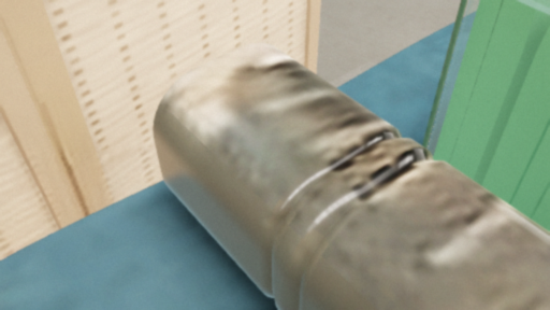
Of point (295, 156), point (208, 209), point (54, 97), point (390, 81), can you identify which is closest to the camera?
point (295, 156)

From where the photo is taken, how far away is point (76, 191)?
0.631 m

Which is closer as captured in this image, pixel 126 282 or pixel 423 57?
pixel 126 282

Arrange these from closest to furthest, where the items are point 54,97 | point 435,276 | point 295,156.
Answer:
point 435,276, point 295,156, point 54,97

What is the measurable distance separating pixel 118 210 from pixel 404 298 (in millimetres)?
117

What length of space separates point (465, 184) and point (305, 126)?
4.2 centimetres

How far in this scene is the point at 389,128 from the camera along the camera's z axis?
14.0 centimetres

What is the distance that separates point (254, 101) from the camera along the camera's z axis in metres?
0.143

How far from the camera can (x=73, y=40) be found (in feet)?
1.771

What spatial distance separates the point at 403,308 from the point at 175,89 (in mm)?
88

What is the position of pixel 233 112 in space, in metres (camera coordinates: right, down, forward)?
(-0.011, -0.012, 0.141)

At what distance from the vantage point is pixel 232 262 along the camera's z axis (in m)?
0.171

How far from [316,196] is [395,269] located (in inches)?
0.98

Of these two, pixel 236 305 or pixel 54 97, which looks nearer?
pixel 236 305

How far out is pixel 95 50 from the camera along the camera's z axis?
0.566 m

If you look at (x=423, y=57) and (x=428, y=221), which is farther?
(x=423, y=57)

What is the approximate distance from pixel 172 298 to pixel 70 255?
0.040 metres

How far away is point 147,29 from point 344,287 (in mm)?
555

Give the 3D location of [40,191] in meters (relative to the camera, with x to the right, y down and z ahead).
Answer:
(-0.266, 0.041, 0.589)

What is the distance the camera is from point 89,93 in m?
0.588

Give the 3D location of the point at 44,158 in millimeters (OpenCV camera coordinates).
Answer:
(-252, 4, 567)

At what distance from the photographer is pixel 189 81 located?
15.2 centimetres

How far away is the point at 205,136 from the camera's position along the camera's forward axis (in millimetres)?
141
